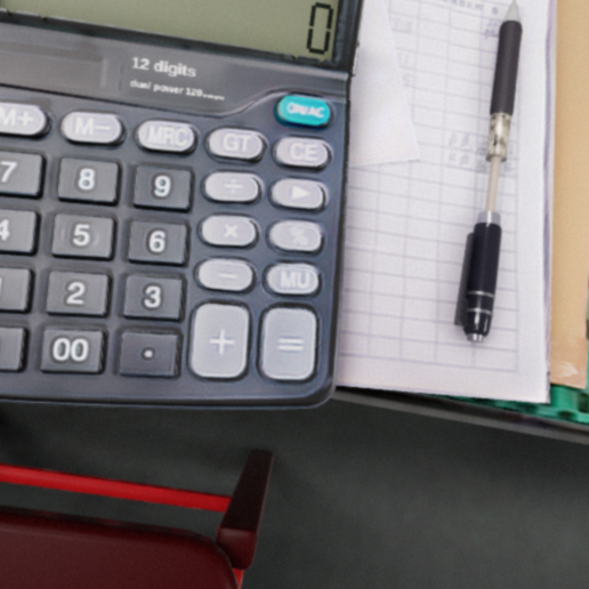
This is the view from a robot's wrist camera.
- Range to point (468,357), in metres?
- Roughly 0.236 metres.
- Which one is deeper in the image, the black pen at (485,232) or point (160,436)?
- Point (160,436).
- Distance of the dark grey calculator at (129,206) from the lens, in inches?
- Roughly 8.1 inches.
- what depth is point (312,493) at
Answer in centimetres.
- Roughly 97.6 centimetres.
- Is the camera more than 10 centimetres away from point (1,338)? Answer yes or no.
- Yes.
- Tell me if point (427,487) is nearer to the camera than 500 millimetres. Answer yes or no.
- No.
